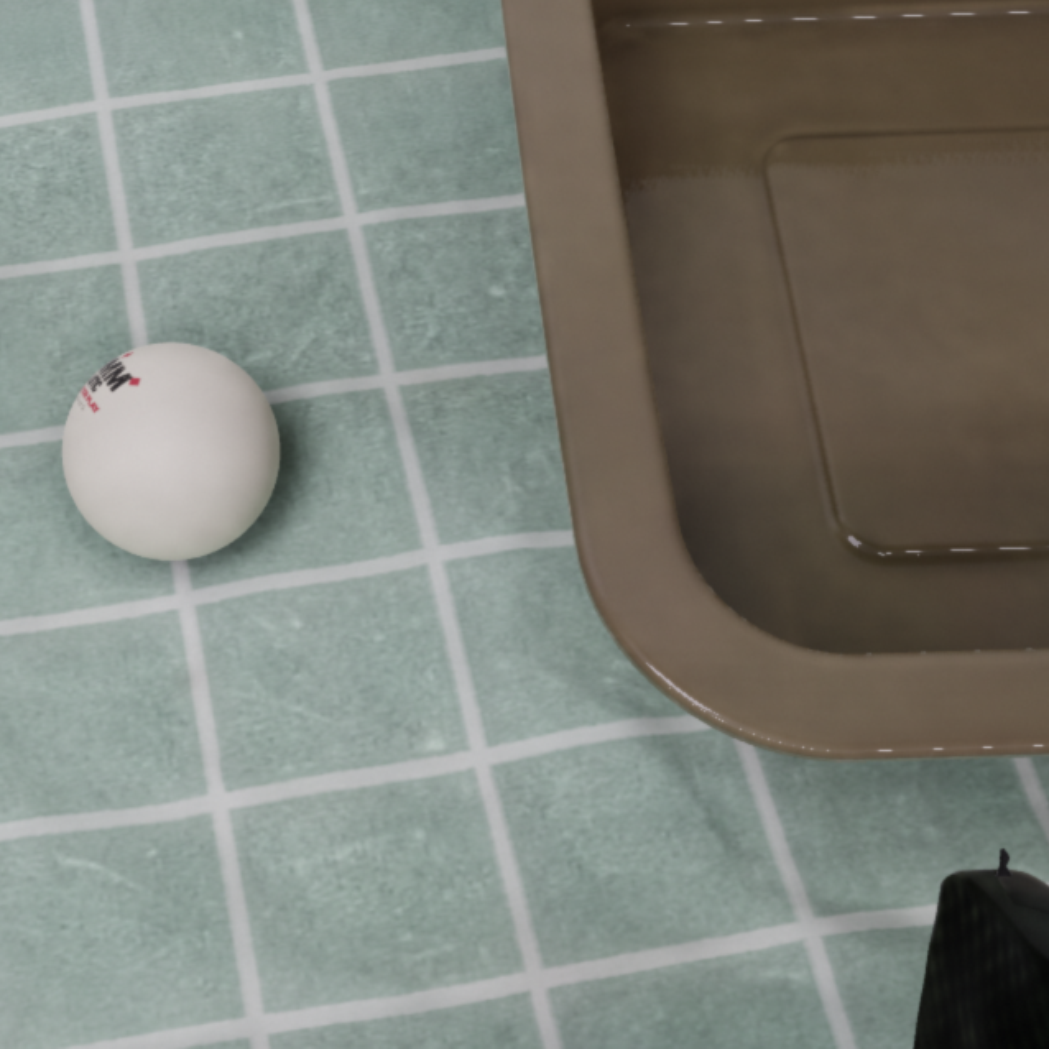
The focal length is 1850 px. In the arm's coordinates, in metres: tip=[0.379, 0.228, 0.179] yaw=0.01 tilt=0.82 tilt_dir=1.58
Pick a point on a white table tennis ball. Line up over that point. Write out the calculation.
White table tennis ball: at (204, 480)
Where the gripper would land: below the image
Gap right in the image ≈ -0.013 m
Gap up in the image ≈ 0.121 m
Image right, in the arm's axes = (cos(yaw), sin(yaw)) = (cos(0.01), sin(0.01)) = (1.000, 0.010)
Image up, in the arm's axes = (-sin(yaw), cos(yaw)) = (-0.010, 1.000)
Move = gap right × image right + gap up × image up = -0.013 × (1.000, 0.010) + 0.121 × (-0.010, 1.000) = (-0.014, 0.121) m
New position = tip + move = (0.379, 0.228) + (-0.014, 0.121) = (0.365, 0.349) m
Distance to move = √((-0.014)² + 0.121²) = 0.122 m
Lined up before the move (within 0.02 m)? 0.122 ≥ 0.02, so no
